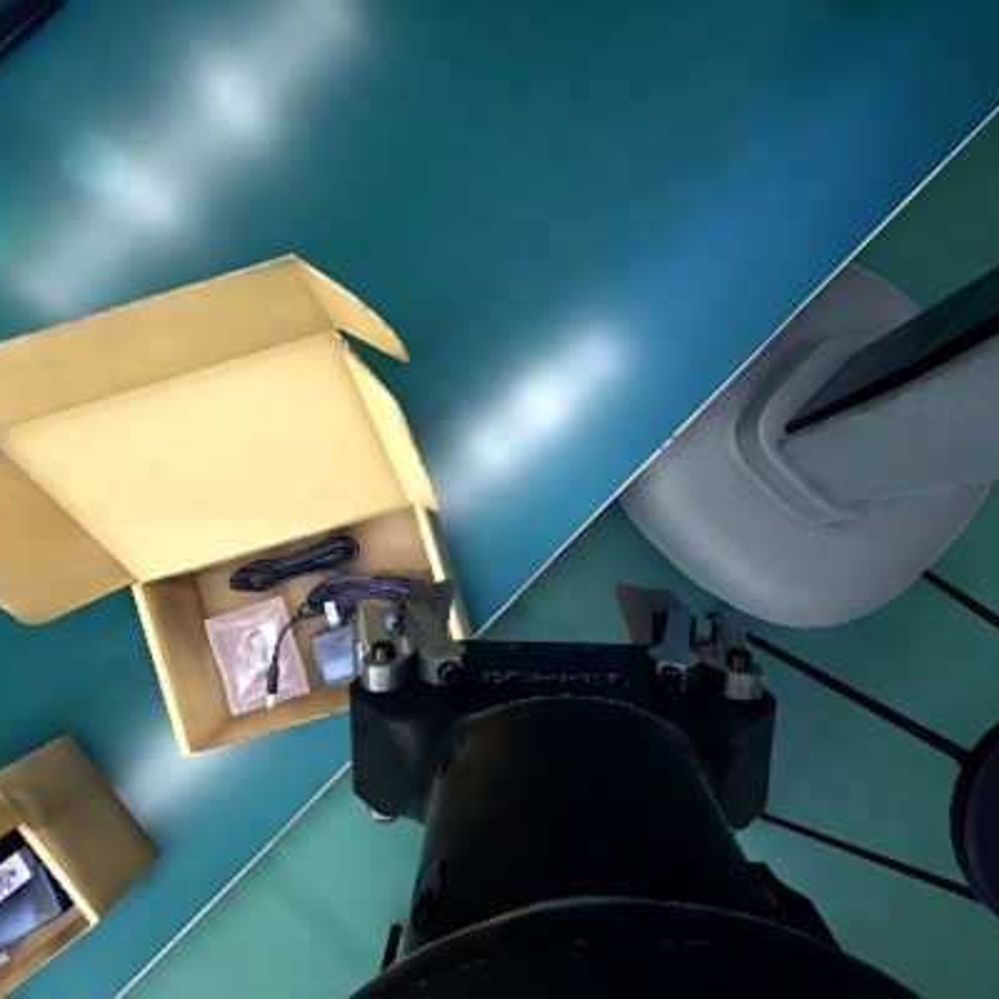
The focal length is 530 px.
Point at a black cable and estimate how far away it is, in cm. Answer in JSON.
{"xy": [295, 565], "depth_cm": 32.8}
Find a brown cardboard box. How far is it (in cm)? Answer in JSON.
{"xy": [121, 490], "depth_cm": 25.1}
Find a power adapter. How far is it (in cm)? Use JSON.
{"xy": [338, 633], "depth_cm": 31.6}
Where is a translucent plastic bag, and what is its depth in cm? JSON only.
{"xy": [241, 643], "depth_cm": 32.4}
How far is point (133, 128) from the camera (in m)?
0.345
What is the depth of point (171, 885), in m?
0.344
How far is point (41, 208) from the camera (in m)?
0.346
